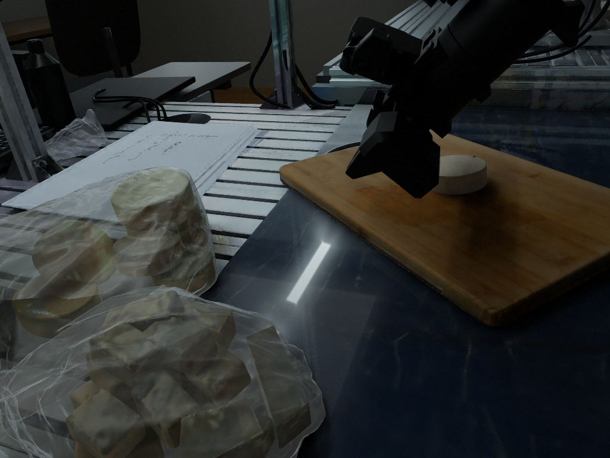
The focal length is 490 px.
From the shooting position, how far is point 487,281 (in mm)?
365

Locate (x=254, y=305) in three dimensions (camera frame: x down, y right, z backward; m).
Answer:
(0.061, -0.041, -0.390)

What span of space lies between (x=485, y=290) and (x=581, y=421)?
4.11 inches

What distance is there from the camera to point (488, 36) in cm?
34.6

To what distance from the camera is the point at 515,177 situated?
0.517 m

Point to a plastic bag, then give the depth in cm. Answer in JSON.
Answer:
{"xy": [77, 144], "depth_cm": 71.3}

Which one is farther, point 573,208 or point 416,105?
point 573,208

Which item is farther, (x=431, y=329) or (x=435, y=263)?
(x=435, y=263)

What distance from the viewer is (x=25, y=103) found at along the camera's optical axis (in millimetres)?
628

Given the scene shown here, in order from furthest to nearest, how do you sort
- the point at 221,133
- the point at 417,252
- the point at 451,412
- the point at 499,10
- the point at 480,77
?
1. the point at 221,133
2. the point at 417,252
3. the point at 480,77
4. the point at 499,10
5. the point at 451,412

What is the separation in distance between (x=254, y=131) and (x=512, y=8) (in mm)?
499

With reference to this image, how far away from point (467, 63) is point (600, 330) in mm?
210

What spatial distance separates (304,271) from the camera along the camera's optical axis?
0.427 m

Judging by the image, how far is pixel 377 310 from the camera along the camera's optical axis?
373mm

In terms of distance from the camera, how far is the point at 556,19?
13.22 inches

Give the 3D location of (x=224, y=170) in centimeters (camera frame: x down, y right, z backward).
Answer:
(-7.8, -10.6, -64.8)

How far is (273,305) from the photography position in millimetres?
388

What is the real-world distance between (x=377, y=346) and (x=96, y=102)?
84.9 centimetres

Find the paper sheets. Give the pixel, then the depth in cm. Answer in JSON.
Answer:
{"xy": [228, 162], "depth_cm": 66.9}
